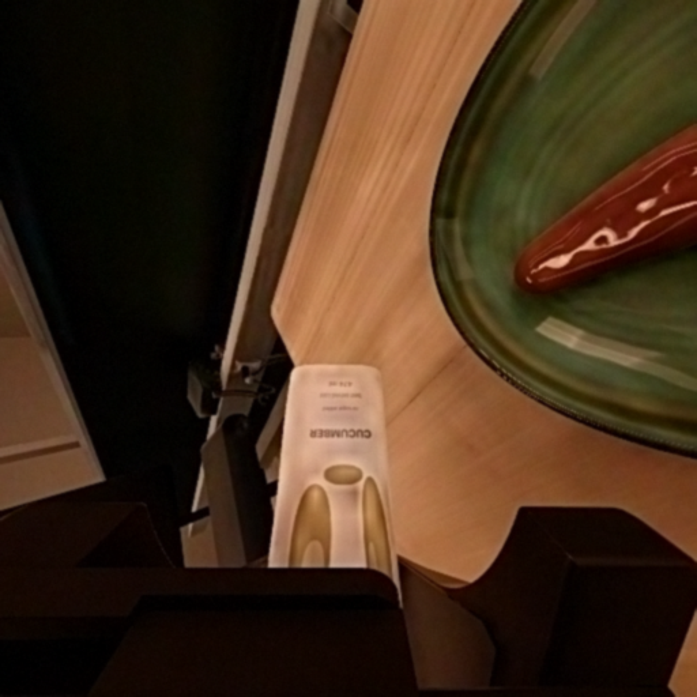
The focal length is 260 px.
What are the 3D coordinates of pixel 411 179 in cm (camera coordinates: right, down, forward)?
(5.4, -14.3, 22.4)

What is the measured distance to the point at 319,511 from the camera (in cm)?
11.5

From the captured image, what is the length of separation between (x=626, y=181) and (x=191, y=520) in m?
1.38

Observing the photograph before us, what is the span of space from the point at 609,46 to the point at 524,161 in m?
0.04

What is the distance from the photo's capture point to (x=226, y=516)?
755 mm

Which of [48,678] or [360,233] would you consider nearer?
[48,678]

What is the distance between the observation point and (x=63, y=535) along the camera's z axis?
37 millimetres

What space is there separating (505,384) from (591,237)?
9.8cm

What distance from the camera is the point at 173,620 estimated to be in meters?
0.03

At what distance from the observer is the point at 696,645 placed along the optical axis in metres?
0.12

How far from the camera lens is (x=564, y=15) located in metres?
0.11

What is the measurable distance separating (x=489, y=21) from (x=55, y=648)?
1.008 feet

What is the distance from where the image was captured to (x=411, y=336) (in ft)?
0.77

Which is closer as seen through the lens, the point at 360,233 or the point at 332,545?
the point at 332,545

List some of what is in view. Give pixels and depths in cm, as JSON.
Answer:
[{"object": "red pepper", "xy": [650, 217], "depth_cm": 9.6}]

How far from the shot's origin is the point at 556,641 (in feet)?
0.13

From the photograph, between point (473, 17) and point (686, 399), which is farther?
point (473, 17)

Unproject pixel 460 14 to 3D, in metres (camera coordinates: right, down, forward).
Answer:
(0.078, -0.231, 0.183)
